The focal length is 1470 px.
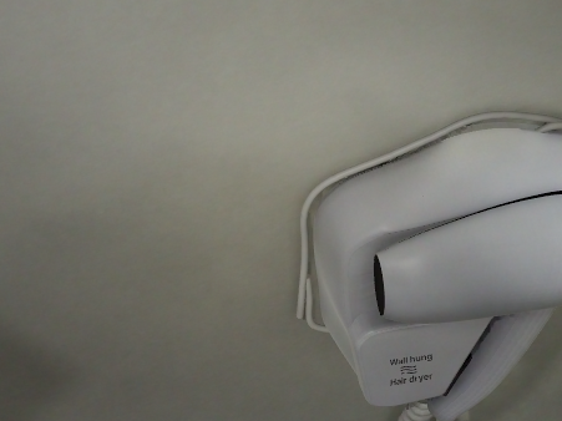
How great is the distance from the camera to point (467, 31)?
0.834 m

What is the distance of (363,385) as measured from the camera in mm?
942

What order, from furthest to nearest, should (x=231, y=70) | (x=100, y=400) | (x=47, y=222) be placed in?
(x=100, y=400) → (x=47, y=222) → (x=231, y=70)

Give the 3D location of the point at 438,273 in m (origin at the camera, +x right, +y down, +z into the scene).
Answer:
(0.093, 0.037, 0.873)

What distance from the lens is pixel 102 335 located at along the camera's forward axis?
0.965 metres

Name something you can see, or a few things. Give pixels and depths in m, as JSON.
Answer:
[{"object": "white wall fixture", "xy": [401, 376], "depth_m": 0.942}]

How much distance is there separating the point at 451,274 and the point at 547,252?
0.059 m

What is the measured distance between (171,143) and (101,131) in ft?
0.143

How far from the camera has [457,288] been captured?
2.885 feet

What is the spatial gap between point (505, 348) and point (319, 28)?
0.859 feet

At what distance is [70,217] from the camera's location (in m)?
0.870

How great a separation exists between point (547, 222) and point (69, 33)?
0.308 metres

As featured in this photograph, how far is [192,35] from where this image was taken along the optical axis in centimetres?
78.5

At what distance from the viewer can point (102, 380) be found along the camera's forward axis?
100.3cm

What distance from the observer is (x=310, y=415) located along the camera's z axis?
3.616 ft

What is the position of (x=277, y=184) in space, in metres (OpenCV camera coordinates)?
(-0.002, -0.016, 0.894)

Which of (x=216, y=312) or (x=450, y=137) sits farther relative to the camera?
(x=216, y=312)

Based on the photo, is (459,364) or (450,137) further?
(459,364)
